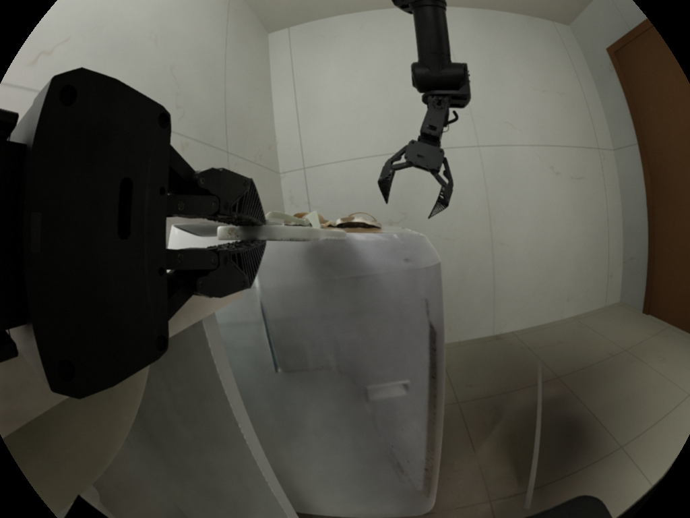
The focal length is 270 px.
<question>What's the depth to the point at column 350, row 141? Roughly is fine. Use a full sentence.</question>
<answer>Along the camera's viewing axis, the point at column 350, row 141 is 165 centimeters out.</answer>
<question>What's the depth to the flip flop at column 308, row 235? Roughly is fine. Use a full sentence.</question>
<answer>Along the camera's viewing axis, the flip flop at column 308, row 235 is 20 centimeters out.</answer>
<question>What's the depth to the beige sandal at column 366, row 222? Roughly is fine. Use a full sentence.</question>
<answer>Along the camera's viewing axis, the beige sandal at column 366, row 222 is 63 centimeters out.</answer>
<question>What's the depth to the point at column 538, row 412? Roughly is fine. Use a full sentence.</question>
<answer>Along the camera's viewing axis, the point at column 538, row 412 is 84 centimeters out.</answer>
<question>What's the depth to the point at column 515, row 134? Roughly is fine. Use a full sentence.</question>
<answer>Along the camera's viewing axis, the point at column 515, row 134 is 147 centimeters out.</answer>
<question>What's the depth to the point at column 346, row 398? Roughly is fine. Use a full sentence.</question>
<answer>Along the camera's viewing axis, the point at column 346, row 398 is 49 centimeters out.</answer>
